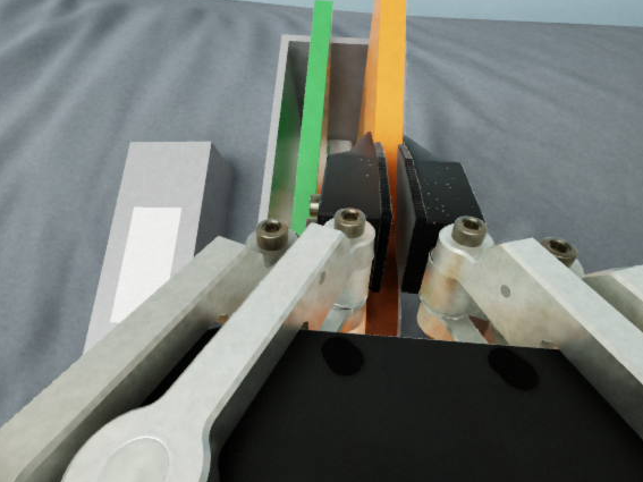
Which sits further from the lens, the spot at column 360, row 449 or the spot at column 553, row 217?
the spot at column 553, row 217
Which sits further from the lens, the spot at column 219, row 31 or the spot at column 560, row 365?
the spot at column 219, row 31
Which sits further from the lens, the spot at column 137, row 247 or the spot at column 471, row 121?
the spot at column 471, row 121
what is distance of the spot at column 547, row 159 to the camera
36.2 cm
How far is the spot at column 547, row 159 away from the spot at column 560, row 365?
38.0 cm
